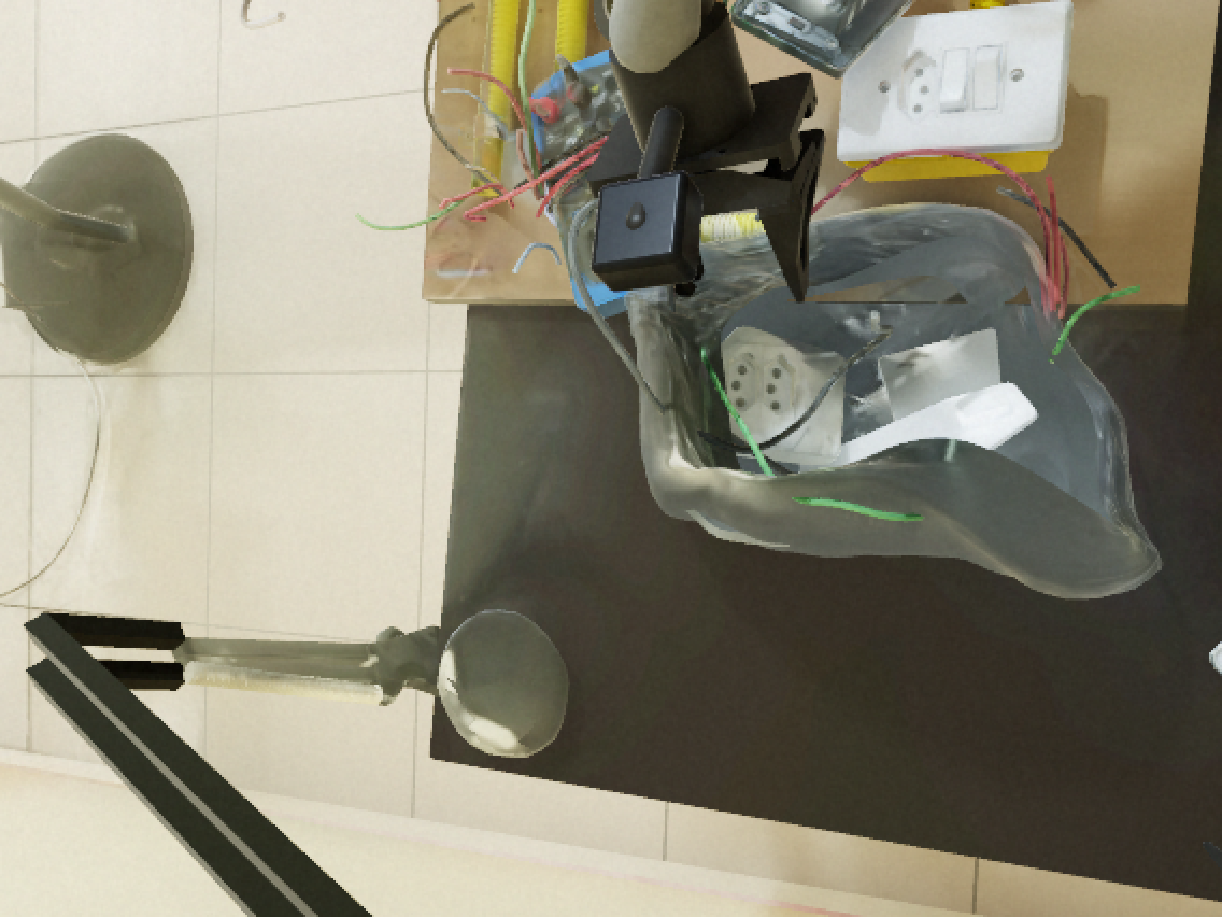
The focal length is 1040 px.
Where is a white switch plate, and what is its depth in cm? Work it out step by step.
Pixel: (885, 80)
Edge pixels: (841, 87), (1069, 74)
Span in pixels = sqrt((1069 - 841)^2 + (87 - 74)^2) = 228 px
Real span: about 11.1 cm
Distance from the camera = focal length * real span / span in pixels = 1040 * 11.1 / 228 = 50.6 cm
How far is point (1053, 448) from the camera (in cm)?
57.9
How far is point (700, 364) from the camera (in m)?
0.525
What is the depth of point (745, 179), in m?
0.475
